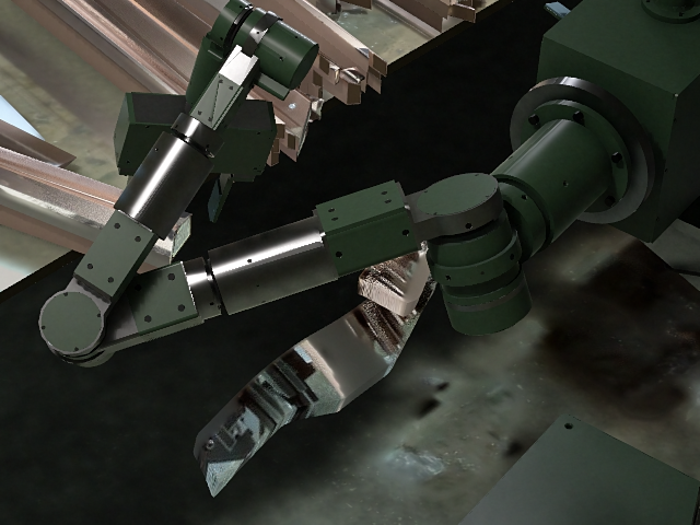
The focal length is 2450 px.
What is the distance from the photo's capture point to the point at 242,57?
2361 millimetres

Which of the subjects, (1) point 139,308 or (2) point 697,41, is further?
(2) point 697,41

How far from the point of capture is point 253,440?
3.40 m

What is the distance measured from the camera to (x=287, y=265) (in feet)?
7.74

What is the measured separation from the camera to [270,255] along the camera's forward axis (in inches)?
92.92

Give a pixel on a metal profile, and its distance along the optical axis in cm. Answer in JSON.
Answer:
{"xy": [162, 43], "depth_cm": 310.7}

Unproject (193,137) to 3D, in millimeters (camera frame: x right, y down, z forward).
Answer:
(-150, -120, 2344)

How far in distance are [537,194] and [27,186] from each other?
72.8cm

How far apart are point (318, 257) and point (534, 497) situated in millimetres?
1033

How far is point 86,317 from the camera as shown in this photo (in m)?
2.34

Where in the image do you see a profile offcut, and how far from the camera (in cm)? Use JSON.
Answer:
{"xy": [258, 411], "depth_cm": 341.7}

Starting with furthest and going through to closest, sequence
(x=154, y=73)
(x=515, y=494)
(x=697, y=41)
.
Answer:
1. (x=515, y=494)
2. (x=154, y=73)
3. (x=697, y=41)

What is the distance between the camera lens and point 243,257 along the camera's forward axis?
7.751 feet

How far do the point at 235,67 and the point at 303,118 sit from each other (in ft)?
2.22

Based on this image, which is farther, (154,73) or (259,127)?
(154,73)

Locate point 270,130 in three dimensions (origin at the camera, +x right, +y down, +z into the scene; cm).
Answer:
(-8.1, -13.4, 249.5)

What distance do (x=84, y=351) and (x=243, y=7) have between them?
0.37m

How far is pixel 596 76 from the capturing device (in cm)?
252.3

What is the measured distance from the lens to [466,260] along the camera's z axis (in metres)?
2.38
